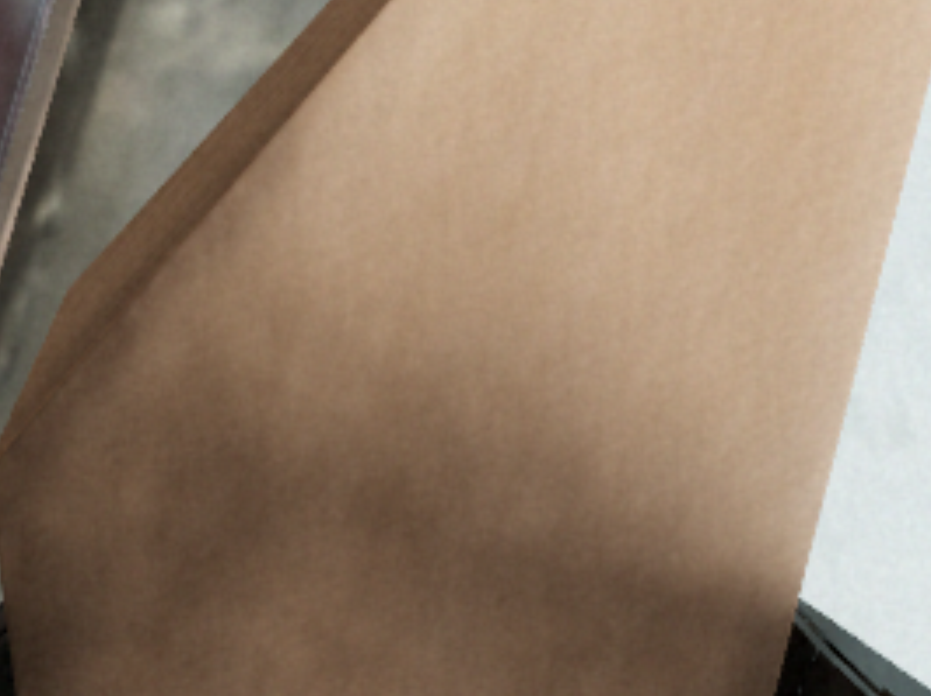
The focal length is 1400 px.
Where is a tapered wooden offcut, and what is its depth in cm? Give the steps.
Location: (355, 515)
Endpoints: (144, 205), (853, 383)
Size in pixels = √((853 - 144)² + (383 - 205)²) = 731 px
Actual size ≈ 6.4 cm
Depth = focal length × actual size / size in pixels = 1400 × 6.4 / 731 = 12.3 cm
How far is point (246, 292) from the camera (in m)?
0.112
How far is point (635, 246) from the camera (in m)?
0.116
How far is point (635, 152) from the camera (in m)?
0.113
